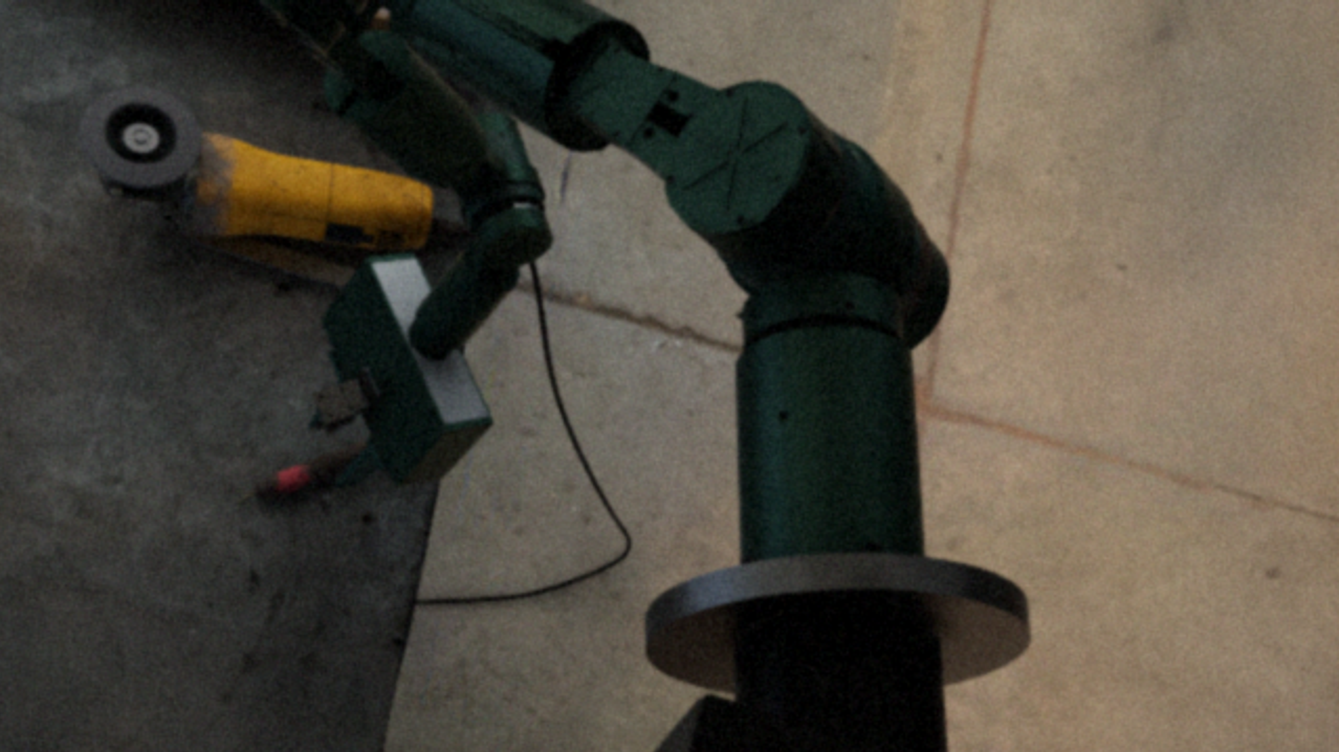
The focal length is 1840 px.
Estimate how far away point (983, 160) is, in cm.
296.3
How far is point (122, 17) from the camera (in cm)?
163.4
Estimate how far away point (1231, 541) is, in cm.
280.2
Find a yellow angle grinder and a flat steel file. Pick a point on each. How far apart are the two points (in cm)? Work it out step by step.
Yellow angle grinder: pixel (237, 177), depth: about 151.2 cm
Flat steel file: pixel (298, 269), depth: about 157.3 cm
Gap across the image: about 7.7 cm
Depth gap = 157.3 - 151.2 = 6.1 cm
Distance = sqrt(gap across the image^2 + depth gap^2) = sqrt(7.7^2 + 6.1^2) = 9.8 cm
